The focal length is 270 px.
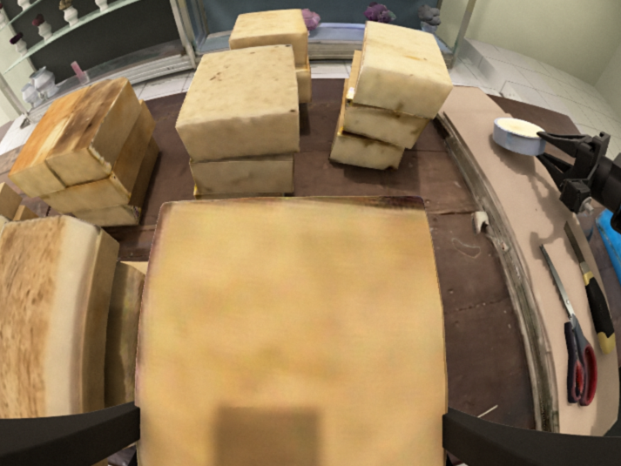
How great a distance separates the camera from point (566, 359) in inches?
7.66

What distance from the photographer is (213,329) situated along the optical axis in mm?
63

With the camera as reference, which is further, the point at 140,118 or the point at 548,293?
the point at 140,118

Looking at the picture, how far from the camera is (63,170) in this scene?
0.20 m

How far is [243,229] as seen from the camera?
75 mm

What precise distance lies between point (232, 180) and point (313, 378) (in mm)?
224

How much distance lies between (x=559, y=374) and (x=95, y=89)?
63.4 centimetres

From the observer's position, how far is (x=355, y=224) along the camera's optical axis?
0.08 metres

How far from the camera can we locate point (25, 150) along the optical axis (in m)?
0.19

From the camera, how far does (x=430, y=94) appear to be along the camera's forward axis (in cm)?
23.0

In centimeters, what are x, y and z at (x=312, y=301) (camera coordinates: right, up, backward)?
(0.0, -1.7, -6.7)

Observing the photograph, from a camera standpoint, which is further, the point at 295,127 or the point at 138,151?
the point at 138,151

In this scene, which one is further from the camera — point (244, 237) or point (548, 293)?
point (548, 293)

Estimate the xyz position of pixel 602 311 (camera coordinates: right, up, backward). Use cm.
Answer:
(37.8, -10.3, -19.9)

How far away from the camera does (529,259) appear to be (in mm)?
249

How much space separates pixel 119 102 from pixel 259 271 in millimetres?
282

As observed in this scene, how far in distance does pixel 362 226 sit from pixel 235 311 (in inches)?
1.63

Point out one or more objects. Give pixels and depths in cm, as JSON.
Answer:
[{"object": "pale block", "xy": [424, 87], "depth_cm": 22.5}, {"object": "orange stained block", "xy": [38, 175], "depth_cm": 18.7}, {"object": "dark stained block", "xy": [92, 126], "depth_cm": 19.0}, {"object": "speckled block", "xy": [247, 104], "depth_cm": 19.1}, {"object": "cream rectangular block", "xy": [362, 120], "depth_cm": 29.1}]
